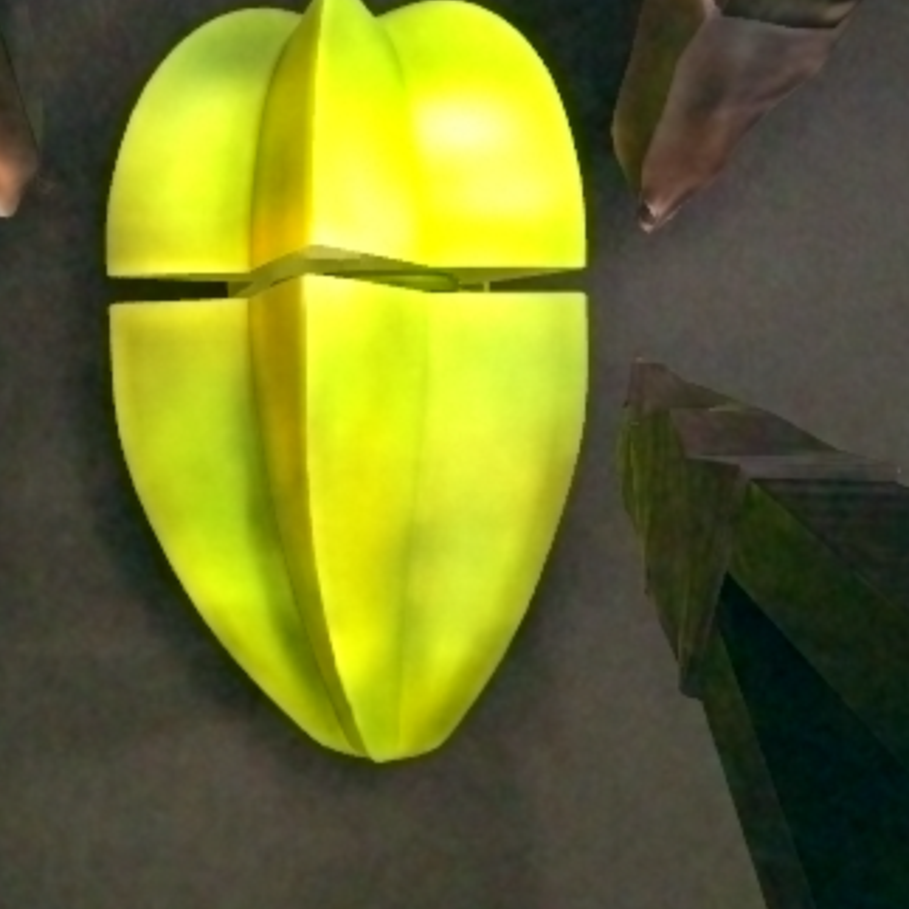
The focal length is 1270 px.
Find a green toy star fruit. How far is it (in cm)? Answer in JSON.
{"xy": [372, 150], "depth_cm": 12.0}
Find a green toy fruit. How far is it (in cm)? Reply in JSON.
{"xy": [294, 443], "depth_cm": 11.5}
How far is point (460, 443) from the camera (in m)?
0.12
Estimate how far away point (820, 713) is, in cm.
9.9
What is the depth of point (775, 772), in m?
0.10
